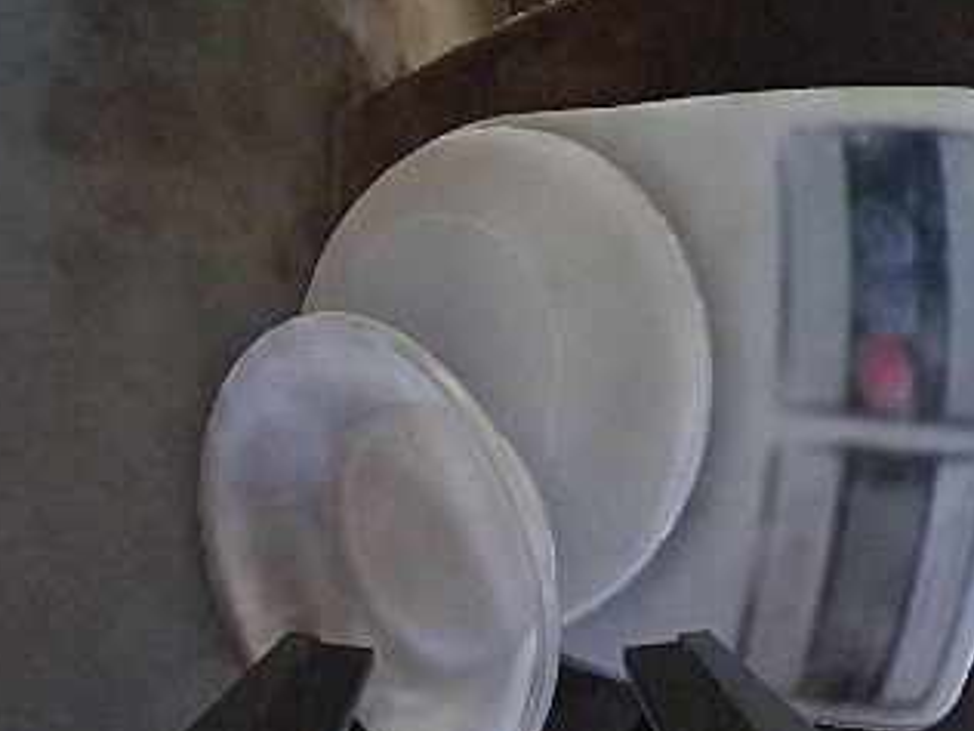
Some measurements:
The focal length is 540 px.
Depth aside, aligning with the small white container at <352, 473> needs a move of 4.3 centimeters to the left and 1.6 centimeters up.
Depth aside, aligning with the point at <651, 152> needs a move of 3.9 centimeters to the right and 10.0 centimeters up.
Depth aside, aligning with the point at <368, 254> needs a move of 3.9 centimeters to the left and 8.2 centimeters up.
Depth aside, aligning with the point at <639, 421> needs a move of 3.0 centimeters to the right and 3.5 centimeters up.
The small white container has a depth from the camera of 15.6 centimeters.
